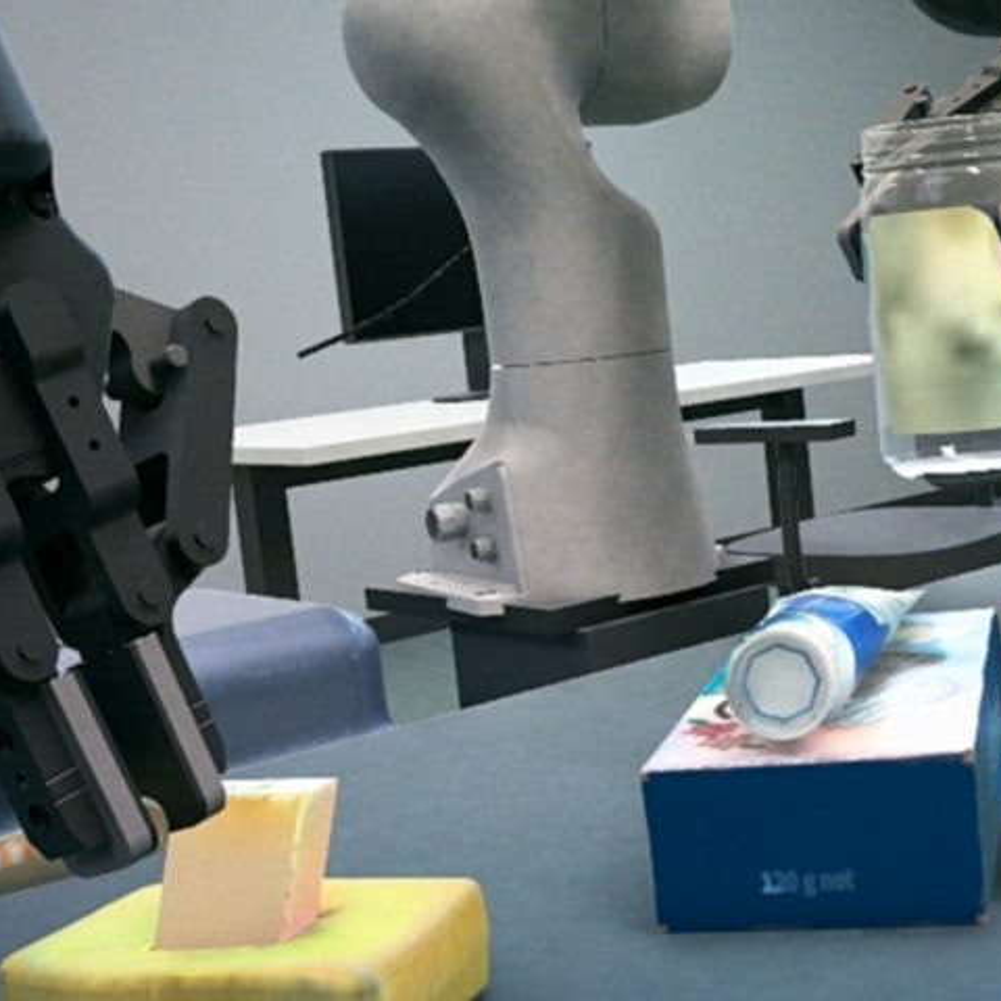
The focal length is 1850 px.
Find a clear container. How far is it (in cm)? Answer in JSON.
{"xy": [945, 393], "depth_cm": 57.6}
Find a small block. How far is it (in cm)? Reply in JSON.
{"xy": [272, 883], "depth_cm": 48.2}
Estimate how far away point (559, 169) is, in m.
1.042
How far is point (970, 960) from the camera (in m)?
0.499
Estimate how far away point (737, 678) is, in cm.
53.7
